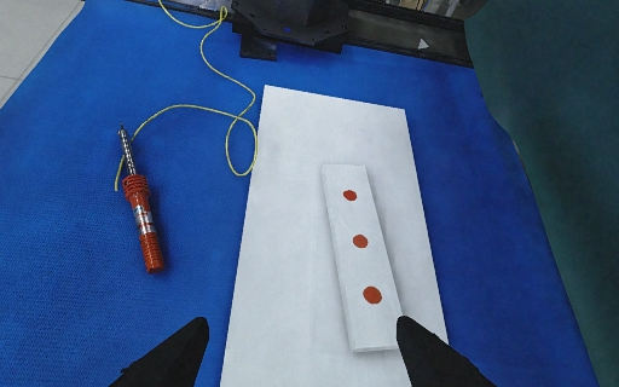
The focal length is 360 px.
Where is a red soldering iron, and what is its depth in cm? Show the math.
Pixel: (139, 190)
Opposite edges: (127, 201), (150, 195)
Size in pixels = sqrt((150 - 127)^2 + (201 - 195)^2) = 24 px
Actual size ≈ 2.4 cm
Depth = focal length * actual size / size in pixels = 360 * 2.4 / 24 = 36.0 cm
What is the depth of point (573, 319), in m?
0.429
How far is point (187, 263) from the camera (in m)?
0.376
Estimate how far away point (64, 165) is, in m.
0.412
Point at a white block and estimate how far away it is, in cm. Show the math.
Pixel: (356, 209)
Opposite edges: (348, 164), (379, 350)
Size in pixels = sqrt((379 - 348)^2 + (350 - 164)^2) = 189 px
Actual size ≈ 21.7 cm
Depth = focal length * actual size / size in pixels = 360 * 21.7 / 189 = 41.3 cm
